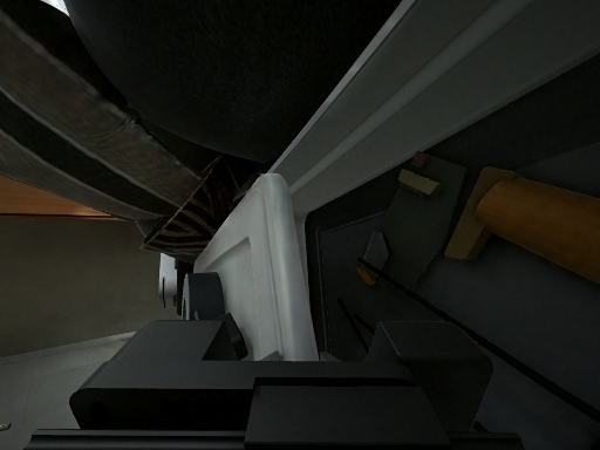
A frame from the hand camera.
Give the 3D distance separating the wooden handle at x=554, y=210 and pixel x=515, y=441. Use cm.
=> Just about 13.5 cm.
From the camera, how far is the wooden handle at x=554, y=210, in cm?
=> About 11.0 cm.
I need to know which is nearer the camera, pixel x=246, y=227 or pixel x=515, y=441.
=> Looks like pixel x=515, y=441.
What distance separates pixel x=191, y=143 from the camera, in cm?
=> Roughly 58.9 cm from the viewpoint.
